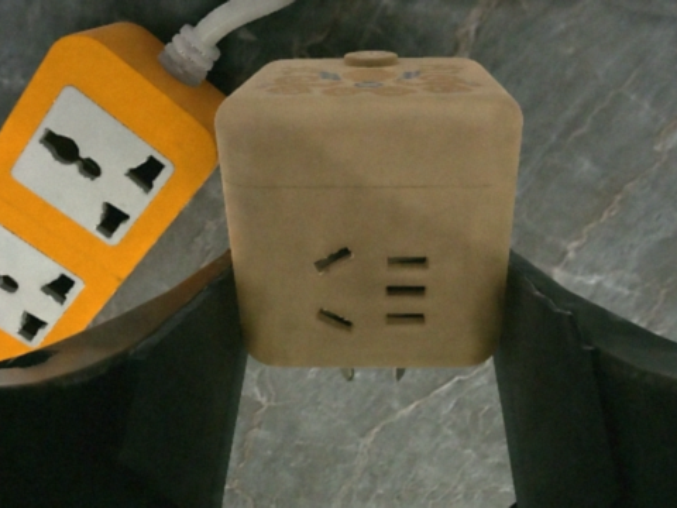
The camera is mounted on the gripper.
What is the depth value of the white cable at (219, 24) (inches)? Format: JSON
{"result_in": 6.2}

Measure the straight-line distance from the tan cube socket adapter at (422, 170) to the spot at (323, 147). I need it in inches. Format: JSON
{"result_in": 0.7}

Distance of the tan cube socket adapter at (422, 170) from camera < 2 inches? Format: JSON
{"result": false}

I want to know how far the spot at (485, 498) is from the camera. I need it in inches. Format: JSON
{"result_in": 10.0}

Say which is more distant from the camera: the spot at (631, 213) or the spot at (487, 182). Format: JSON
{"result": "spot at (631, 213)"}

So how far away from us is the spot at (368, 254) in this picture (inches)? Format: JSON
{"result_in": 4.4}

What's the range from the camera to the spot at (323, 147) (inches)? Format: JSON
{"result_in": 4.0}

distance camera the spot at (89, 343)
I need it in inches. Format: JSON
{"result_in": 3.4}

